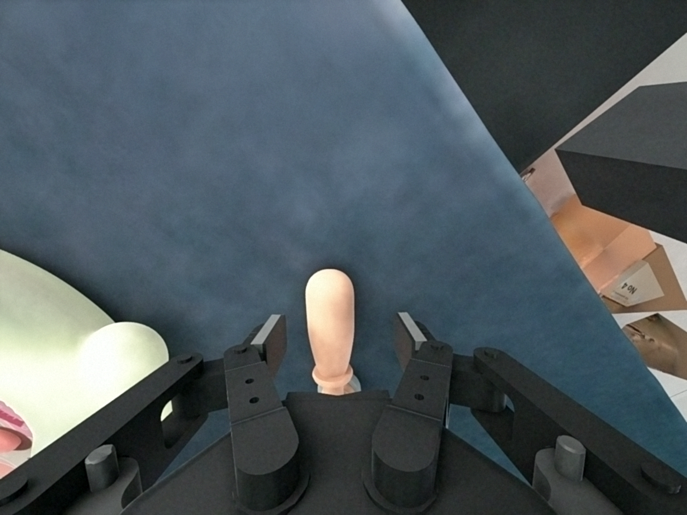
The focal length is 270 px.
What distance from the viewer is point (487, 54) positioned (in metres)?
0.567

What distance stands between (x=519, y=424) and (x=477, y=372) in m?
0.020

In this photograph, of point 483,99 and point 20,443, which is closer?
point 20,443

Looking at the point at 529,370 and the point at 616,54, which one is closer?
the point at 529,370

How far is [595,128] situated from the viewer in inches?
17.10

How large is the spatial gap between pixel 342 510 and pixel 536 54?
2.688 feet

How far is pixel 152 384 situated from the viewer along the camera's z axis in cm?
8.3

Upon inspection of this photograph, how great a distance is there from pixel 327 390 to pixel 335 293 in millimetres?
66

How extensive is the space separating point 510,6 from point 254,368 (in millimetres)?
787

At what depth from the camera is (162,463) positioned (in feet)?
0.260

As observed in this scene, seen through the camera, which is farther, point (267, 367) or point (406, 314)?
point (406, 314)

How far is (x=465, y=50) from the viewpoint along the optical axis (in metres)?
0.563

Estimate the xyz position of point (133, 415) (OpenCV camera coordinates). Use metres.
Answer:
(-0.056, 0.042, 0.070)

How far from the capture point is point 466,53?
1.856 ft

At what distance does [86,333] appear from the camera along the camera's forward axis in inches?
5.93

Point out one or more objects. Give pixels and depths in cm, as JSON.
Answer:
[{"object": "toy hammer", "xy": [332, 324], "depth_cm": 14.5}]

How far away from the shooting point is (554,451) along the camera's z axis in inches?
2.60

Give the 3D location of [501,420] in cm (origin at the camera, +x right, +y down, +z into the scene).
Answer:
(5.5, 5.6, 9.2)
